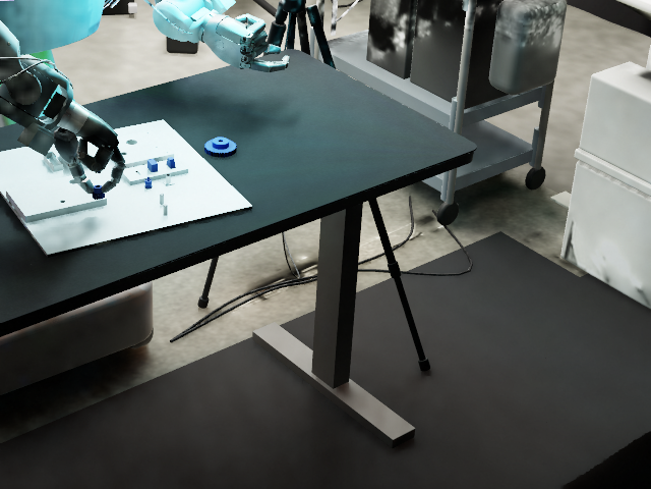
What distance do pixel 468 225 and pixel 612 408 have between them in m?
0.88

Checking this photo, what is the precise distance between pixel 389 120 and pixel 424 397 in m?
0.76

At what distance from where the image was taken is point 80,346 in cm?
304.2

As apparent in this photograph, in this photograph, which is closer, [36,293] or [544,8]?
[36,293]

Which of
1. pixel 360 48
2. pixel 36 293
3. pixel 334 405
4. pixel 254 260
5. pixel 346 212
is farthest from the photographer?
pixel 360 48

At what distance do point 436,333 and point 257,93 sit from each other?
90.0cm

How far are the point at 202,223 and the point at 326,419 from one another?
87.8 centimetres

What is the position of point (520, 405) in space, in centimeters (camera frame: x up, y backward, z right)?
(-38.2, -313.0, 46.1)

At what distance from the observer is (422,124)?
8.875 ft

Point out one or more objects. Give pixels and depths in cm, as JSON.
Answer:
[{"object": "light stand", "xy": [314, 15], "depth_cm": 298.8}]

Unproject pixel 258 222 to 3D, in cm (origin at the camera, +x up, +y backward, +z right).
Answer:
(3.9, -233.3, -11.8)

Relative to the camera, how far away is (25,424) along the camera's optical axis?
2980mm

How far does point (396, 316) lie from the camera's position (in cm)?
342.4

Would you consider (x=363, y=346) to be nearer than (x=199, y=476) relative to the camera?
No

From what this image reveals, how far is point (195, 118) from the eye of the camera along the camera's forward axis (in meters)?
2.67

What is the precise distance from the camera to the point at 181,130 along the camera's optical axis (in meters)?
2.62

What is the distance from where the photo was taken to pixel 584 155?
3.52 m

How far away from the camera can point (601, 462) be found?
297.1 cm
